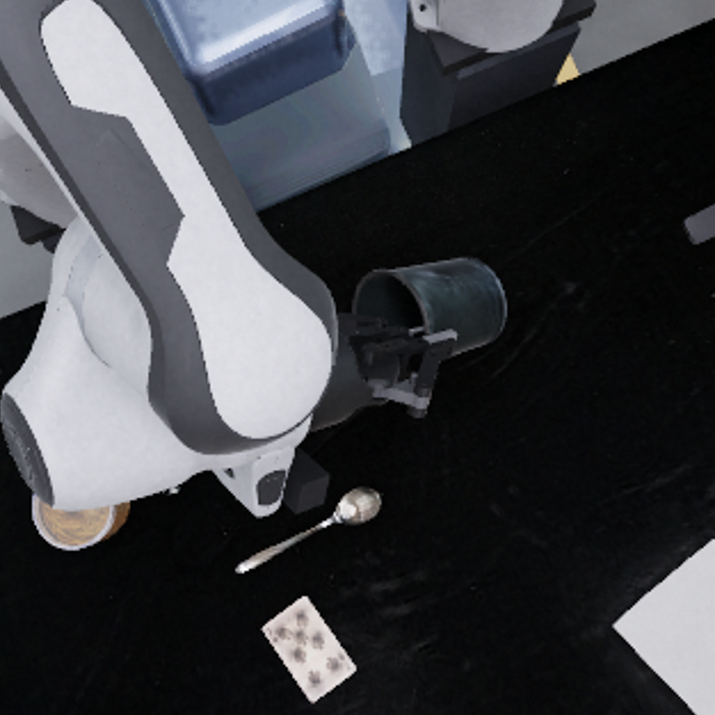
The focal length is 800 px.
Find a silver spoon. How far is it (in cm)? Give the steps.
Pixel: (362, 496)
Opposite edges: (238, 566), (379, 496)
Apparent size = sqrt((379 - 238)^2 + (566 - 496)^2) = 157 px
Real size ≈ 16.1 cm
Depth = focal length * real size / apparent size = 800 * 16.1 / 157 = 82.0 cm
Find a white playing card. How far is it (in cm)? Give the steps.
Pixel: (314, 649)
Opposite edges: (283, 612), (335, 687)
Apparent size = sqrt((335 - 283)^2 + (687 - 612)^2) = 91 px
Real size ≈ 8.6 cm
Depth = focal length * real size / apparent size = 800 * 8.6 / 91 = 75.6 cm
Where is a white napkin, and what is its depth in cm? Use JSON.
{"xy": [711, 668], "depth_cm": 73.3}
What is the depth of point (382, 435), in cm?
82.4
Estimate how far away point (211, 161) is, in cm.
31.9
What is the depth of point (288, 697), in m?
0.795
